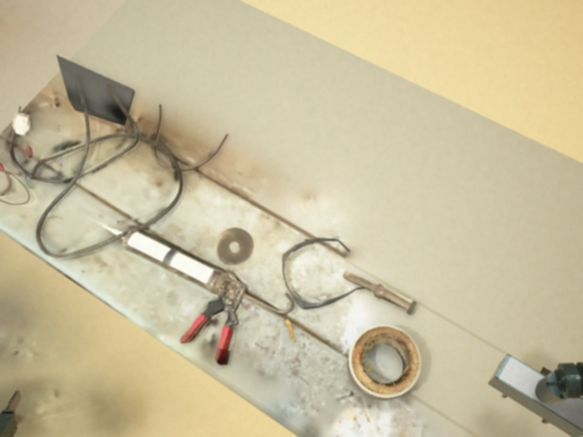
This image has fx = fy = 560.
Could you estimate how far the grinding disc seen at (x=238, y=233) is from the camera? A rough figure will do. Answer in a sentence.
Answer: The camera sees the grinding disc seen at (x=238, y=233) at a depth of 1.3 m.
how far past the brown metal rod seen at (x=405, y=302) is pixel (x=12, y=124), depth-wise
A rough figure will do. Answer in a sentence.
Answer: The difference in camera distance, pixel (x=12, y=124) minus the brown metal rod seen at (x=405, y=302), is 0.2 m.
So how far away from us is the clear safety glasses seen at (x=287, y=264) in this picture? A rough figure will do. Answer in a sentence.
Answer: In camera coordinates, the clear safety glasses seen at (x=287, y=264) have a depth of 1.3 m.
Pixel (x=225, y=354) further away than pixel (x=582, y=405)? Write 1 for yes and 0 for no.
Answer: 1
